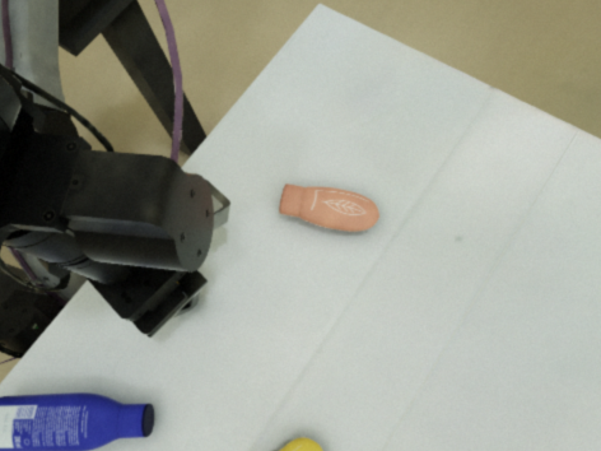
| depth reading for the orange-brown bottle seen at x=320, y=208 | 39.0 cm |
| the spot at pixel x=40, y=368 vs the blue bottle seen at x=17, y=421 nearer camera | the blue bottle seen at x=17, y=421 |
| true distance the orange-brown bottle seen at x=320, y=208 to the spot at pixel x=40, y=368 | 33.6 cm |
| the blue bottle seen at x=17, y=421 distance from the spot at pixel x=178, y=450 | 14.9 cm |
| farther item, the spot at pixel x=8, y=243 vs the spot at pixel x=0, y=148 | the spot at pixel x=8, y=243 |
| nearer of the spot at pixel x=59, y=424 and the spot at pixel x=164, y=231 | the spot at pixel x=164, y=231 |
